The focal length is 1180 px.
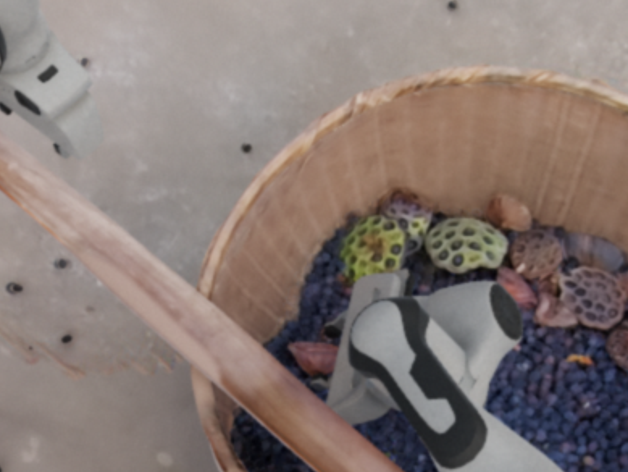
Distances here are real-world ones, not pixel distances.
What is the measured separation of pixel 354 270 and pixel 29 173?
46.4cm

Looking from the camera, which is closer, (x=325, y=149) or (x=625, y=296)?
(x=325, y=149)

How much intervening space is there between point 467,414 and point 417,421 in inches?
2.22

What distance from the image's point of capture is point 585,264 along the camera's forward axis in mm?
1609

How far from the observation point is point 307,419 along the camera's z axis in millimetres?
1241

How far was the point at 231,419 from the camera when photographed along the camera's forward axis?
1.50 meters

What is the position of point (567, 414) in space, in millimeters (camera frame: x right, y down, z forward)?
(322, 227, 1477)

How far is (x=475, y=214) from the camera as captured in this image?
167.0cm

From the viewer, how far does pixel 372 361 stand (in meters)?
1.24

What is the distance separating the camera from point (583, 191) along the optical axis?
1.58m

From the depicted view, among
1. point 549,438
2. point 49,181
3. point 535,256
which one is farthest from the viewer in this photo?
point 535,256

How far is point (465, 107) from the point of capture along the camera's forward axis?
1.52 metres

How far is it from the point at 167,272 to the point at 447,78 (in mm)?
416

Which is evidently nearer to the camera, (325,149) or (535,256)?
(325,149)

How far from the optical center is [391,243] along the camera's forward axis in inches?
62.57

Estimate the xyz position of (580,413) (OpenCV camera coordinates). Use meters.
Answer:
(0.339, 0.225, 1.477)

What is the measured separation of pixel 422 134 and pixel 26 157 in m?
0.52

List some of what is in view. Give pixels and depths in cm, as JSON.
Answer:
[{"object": "round woven basket", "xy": [580, 131], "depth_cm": 150.3}, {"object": "long wooden pole", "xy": [234, 369], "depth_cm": 126.0}]
